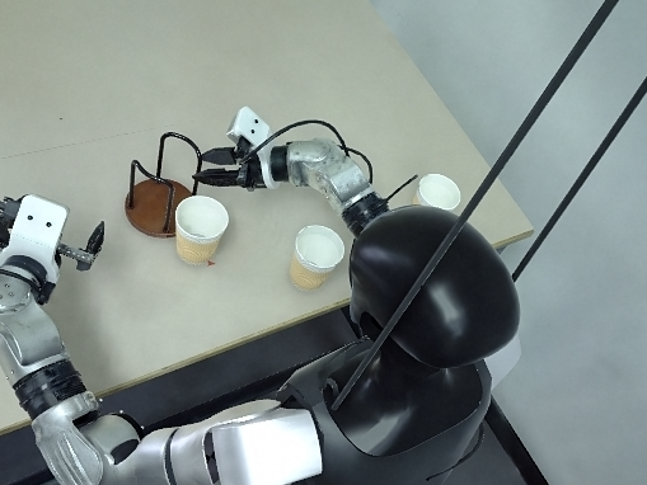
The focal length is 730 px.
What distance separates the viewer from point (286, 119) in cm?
127.6

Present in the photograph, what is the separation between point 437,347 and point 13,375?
0.447 metres

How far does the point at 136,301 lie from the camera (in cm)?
100.9

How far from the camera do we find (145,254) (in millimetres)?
1054

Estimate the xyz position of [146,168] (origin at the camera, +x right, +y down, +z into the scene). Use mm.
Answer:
(-271, -115, 1140)

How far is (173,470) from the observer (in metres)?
0.658

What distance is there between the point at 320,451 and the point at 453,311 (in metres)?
0.215

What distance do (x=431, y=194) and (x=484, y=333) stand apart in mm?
703

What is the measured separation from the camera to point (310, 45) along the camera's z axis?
1404mm

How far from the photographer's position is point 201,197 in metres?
1.031

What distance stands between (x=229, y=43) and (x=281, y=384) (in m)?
0.770

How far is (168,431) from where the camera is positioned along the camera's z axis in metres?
0.691

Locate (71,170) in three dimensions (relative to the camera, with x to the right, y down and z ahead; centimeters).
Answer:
(-37.2, -10.6, 110.2)

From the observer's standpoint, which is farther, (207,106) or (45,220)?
(207,106)

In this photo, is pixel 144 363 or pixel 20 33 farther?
pixel 20 33

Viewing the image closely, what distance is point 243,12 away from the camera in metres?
1.406

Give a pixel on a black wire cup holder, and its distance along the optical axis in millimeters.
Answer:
(150,202), 1095 millimeters

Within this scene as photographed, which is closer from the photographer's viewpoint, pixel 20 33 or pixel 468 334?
pixel 468 334
